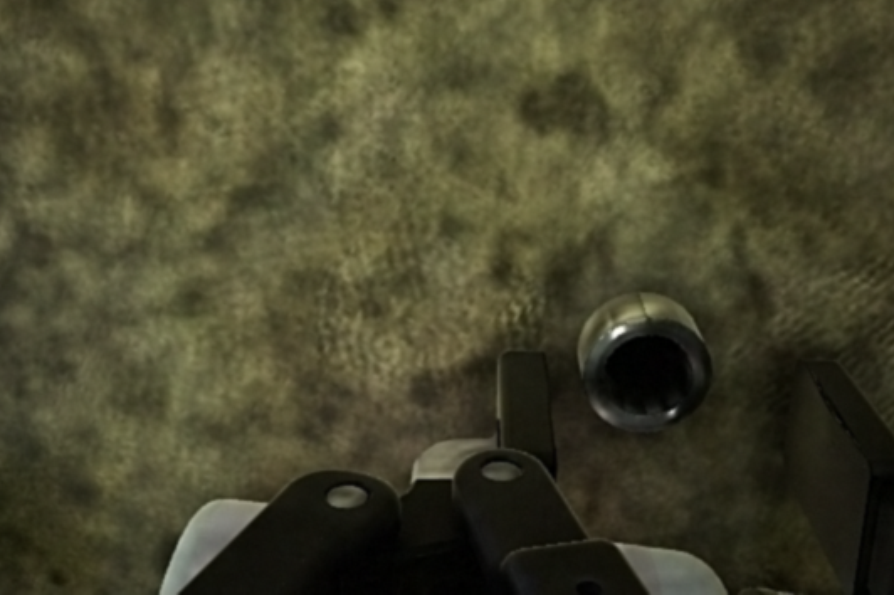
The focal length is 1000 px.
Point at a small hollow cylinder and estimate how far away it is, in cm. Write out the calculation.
Position in the image: (641, 390)
Edges: (631, 294), (658, 429)
Span in the image = √((658 − 631)² + (429 − 294)²) = 138 px
Actual span ≈ 2.2 cm
Distance = focal length × actual span / span in the image = 1000 × 2.2 / 138 = 15.9 cm
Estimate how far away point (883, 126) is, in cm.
15.2
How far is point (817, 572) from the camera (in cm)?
18.1
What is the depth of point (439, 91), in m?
0.151
